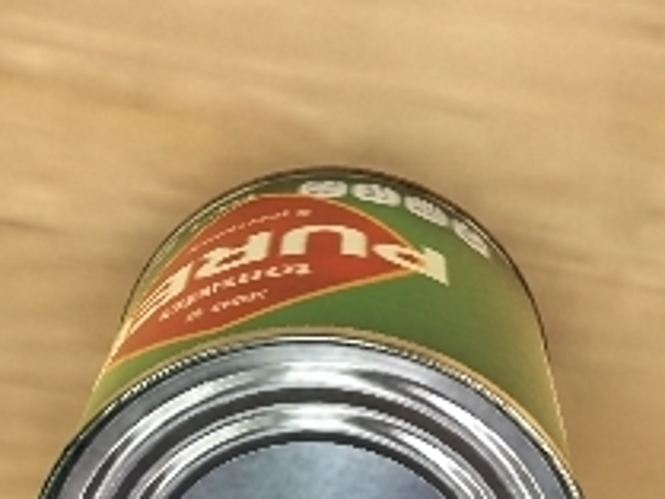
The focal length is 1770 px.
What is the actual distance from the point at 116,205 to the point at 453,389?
0.286ft

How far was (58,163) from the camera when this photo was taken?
0.868ft

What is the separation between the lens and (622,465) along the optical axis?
0.276 metres

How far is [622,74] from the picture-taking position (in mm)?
258

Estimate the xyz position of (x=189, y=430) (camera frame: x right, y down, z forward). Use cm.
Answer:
(-1.6, 2.0, 19.7)

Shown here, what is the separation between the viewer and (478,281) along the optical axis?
0.771ft

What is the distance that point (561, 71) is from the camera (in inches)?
10.16

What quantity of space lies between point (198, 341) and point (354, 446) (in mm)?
21

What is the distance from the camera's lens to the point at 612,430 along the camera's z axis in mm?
274

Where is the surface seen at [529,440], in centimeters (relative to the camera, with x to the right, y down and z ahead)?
(2.2, 2.1, 19.7)

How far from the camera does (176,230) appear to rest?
264 millimetres

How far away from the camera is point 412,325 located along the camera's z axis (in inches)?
7.95

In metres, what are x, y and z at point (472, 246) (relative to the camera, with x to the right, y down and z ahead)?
(0.020, 0.000, 0.250)

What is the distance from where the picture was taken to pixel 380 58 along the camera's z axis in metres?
0.258
